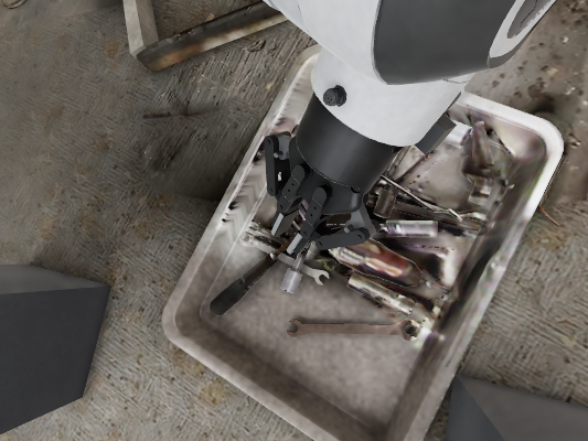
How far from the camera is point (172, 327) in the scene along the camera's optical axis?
0.368 metres

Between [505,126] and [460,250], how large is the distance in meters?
0.136

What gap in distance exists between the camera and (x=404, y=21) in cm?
7.3

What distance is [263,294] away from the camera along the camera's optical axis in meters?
0.377

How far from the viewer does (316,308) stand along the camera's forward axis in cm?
36.0

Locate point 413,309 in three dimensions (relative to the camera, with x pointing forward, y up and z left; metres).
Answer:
(0.320, -0.091, -0.122)

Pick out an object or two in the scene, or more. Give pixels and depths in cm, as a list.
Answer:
- dark handled screwdriver [221,304]: 36.4 cm
- small spanner [378,330]: 33.6 cm

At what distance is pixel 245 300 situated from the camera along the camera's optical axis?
382 mm

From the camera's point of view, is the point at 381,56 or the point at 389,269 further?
the point at 389,269

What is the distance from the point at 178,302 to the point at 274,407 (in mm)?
154

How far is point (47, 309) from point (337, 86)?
0.371 metres

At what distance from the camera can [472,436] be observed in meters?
0.245

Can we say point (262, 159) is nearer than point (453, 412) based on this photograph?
No

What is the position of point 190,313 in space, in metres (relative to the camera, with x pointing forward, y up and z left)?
(0.384, -0.110, 0.122)

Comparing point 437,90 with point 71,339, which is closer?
point 437,90

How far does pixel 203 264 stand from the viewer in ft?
1.227

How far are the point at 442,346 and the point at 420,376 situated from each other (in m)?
0.039

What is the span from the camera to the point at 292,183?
0.281 metres
